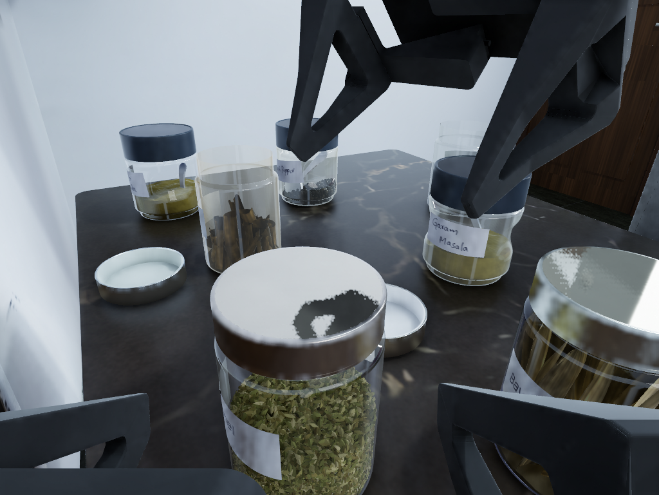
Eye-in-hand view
Work out which of the cinnamon jar at (226, 184) and the spot at pixel (594, 343) is closer to the camera.
the spot at pixel (594, 343)
The garam masala jar at (482, 256) is how far from the camera? Roughly is fine.
37cm
What depth does the camera see the spot at pixel (571, 217) at? Roughly is fine.
55cm
Give me the direct distance from the cinnamon jar at (226, 184) to the garam masala jar at (482, 256). Roughly is fine.
24cm
which one closer to camera, the spot at pixel (227, 278) or the spot at pixel (82, 409)?
the spot at pixel (82, 409)
What's the range from the camera to the spot at pixel (311, 85)? Roughly is fine.
19cm
